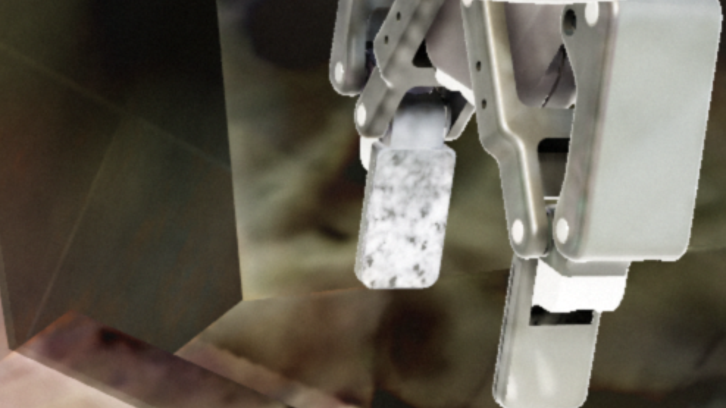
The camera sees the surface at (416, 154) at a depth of 60 centimetres.
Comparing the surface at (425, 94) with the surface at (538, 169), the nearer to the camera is the surface at (538, 169).
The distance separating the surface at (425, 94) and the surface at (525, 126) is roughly 9 centimetres.
